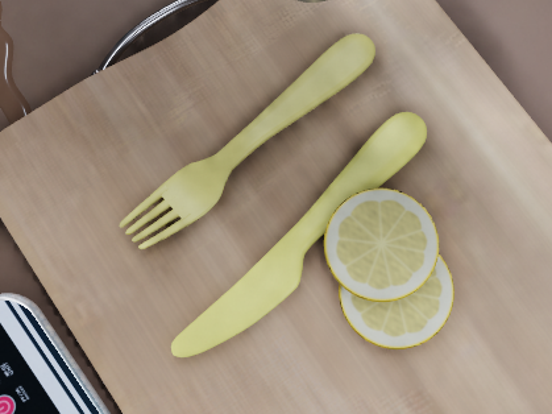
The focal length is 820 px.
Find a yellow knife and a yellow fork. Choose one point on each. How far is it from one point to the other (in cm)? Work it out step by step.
Yellow knife: at (374, 172), depth: about 42.2 cm
Yellow fork: at (349, 57), depth: about 43.8 cm
Offset in the image plane: about 6.3 cm
Depth offset = 43.8 - 42.2 = 1.6 cm
Total distance = sqrt(offset in the image plane^2 + depth offset^2) = sqrt(6.3^2 + 1.6^2) = 6.5 cm
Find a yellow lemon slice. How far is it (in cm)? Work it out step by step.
Location: (358, 248)
Edge pixels: (324, 245), (438, 245)
Span in pixels = 438 - 324 = 114 px
Physical span: about 5.7 cm
Depth = focal length * physical span / span in pixels = 820 * 5.7 / 114 = 41.0 cm
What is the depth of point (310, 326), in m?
0.408
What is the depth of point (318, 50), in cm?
44.5
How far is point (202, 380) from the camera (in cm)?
40.1
